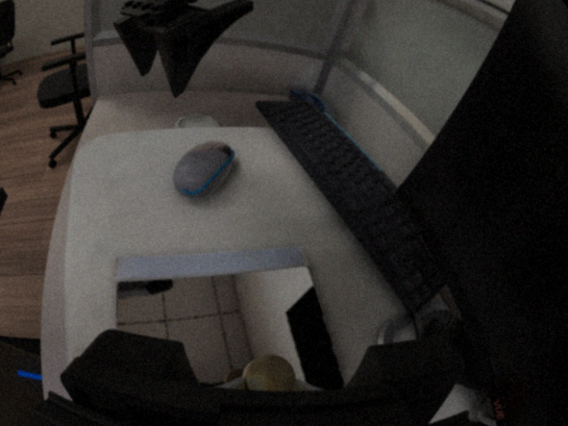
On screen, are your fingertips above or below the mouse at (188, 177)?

Below

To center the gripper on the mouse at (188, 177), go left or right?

Left

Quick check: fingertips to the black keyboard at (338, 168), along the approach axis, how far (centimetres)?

Approx. 27.5 cm

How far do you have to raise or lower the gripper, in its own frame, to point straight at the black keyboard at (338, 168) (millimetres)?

113 mm up

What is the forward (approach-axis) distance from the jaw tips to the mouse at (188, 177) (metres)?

Approx. 0.175 m

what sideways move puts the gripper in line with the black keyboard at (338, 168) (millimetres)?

101 mm right

